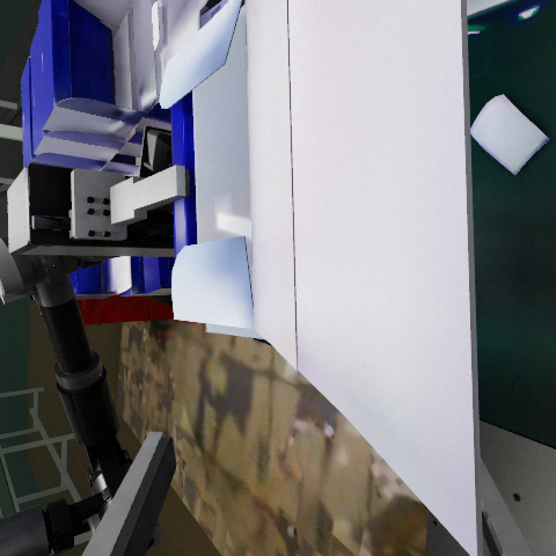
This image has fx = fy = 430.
What's the planar correction from the current tool axis to the point at (264,207) in cm? Roughly is fine.
Answer: Left 1 cm, then up 7 cm.
What is the current distance between the fingertips and the white paper slip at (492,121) in cm? Roughly is fine.
Answer: 35 cm.
How far is the point at (264,207) in front of your fingers, counting only the direction they point in cm? Roughly is fine.
Answer: 2 cm.
Tell me the sideways offset of the point at (497,23) relative to the end effector. Use cm. Roughly is fine.
Answer: Right 17 cm.
Moving forward 60 cm along where it's aimed, does the hand stay short of the point at (497,23)?
Answer: Nope.
